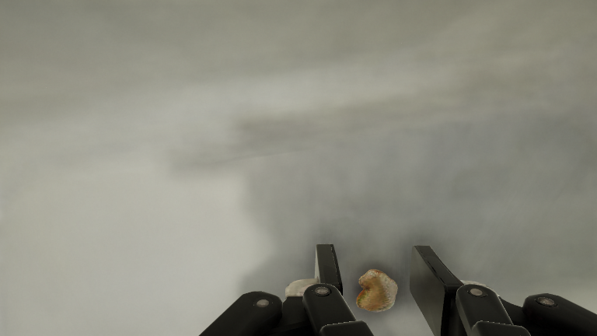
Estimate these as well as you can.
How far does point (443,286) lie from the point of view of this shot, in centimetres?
The camera is 12.6 cm from point (443,286).
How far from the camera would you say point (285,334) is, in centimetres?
Looks like 10.8 cm.
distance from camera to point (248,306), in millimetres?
Somewhere near 110 mm.
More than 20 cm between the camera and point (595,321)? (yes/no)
No
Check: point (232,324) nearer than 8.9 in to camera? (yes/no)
Yes
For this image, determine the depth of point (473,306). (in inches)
4.3 in from the camera.
